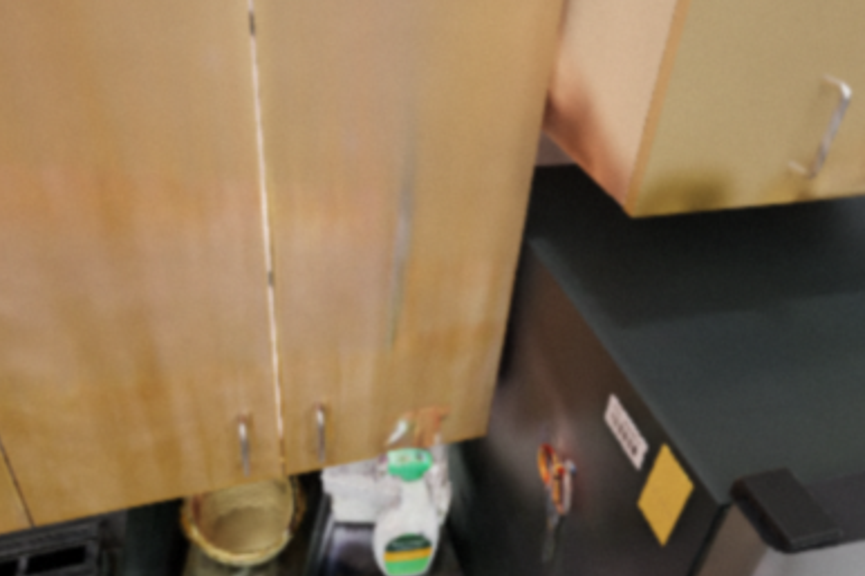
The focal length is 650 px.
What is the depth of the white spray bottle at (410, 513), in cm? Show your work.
Real size ≈ 9.1 cm
Endpoints: (380, 513), (436, 513)
Apparent size = 436 - 380 = 56 px
Depth = focal length × real size / apparent size = 650 × 9.1 / 56 = 105.6 cm
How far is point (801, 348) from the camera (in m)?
0.79
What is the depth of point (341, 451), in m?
1.03
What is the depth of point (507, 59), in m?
0.76
